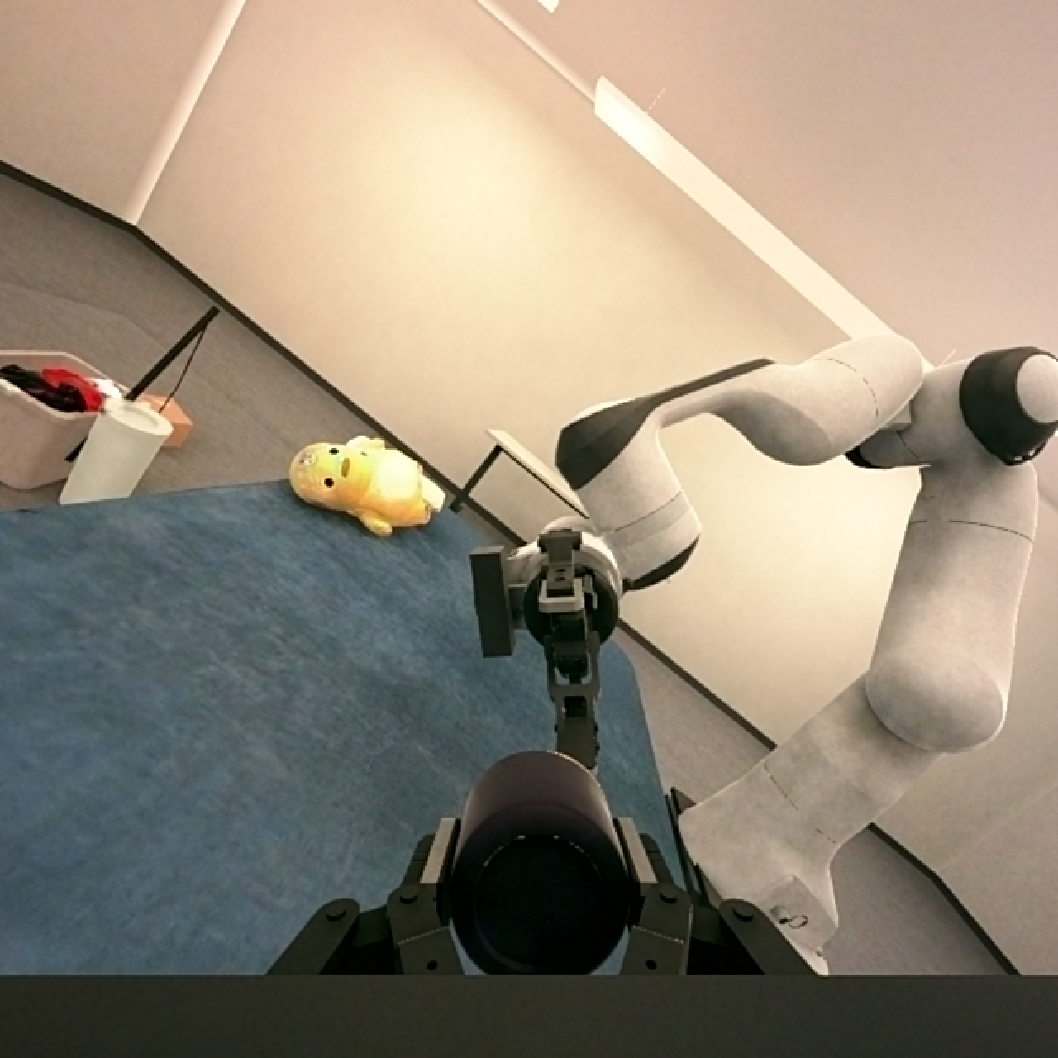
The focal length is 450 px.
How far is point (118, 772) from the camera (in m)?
0.255
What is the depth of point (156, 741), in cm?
27.9
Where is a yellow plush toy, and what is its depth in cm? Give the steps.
Pixel: (395, 498)
Opposite edges: (302, 451), (431, 511)
Span in the image = √((431 - 302)² + (511 - 451)²) = 142 px
Real span ≈ 20.1 cm
Depth = focal length · real span / span in the image = 450 · 20.1 / 142 = 63.7 cm
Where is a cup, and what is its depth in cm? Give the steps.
Pixel: (514, 868)
Opposite edges: (452, 862), (624, 862)
Span in the image = 624 - 452 = 172 px
Real span ≈ 5.4 cm
Depth = focal length · real span / span in the image = 450 · 5.4 / 172 = 14.1 cm
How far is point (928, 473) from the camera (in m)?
0.544
